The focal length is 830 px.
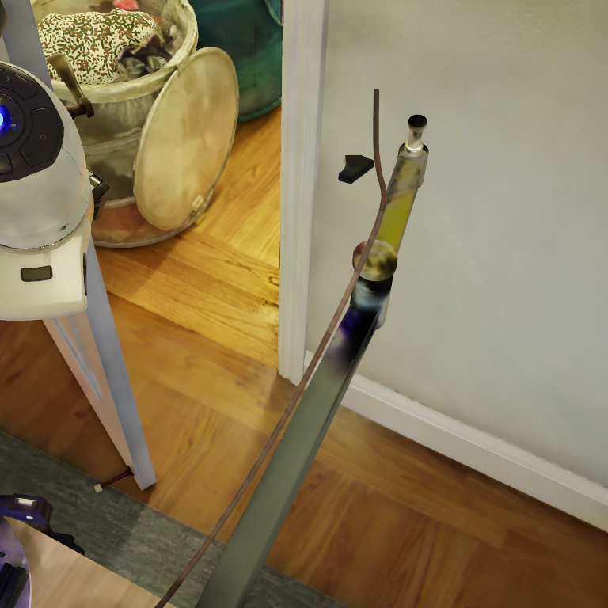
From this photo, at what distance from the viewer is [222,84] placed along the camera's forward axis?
192.2cm

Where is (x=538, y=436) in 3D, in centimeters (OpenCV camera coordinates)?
(44.0, 24.9, 155.0)

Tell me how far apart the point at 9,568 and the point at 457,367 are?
0.961 metres

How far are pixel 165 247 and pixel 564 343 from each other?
107.6 centimetres

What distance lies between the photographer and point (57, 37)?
182.9 centimetres

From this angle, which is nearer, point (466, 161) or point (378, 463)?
point (466, 161)

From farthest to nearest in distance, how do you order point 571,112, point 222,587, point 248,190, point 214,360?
point 248,190, point 214,360, point 571,112, point 222,587

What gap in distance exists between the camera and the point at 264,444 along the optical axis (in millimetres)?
1742

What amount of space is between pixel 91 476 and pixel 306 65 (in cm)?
96.9

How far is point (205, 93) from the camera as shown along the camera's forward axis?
6.130 feet

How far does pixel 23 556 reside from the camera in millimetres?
755

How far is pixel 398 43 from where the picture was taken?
1.066m

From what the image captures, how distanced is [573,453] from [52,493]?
1.017 metres

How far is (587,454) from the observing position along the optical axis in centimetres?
151.8

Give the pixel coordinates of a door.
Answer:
(85,359)

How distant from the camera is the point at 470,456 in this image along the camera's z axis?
1.693m

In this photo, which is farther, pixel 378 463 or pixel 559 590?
pixel 378 463

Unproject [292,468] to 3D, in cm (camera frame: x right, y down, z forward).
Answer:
(-0.7, 9.7, 48.6)
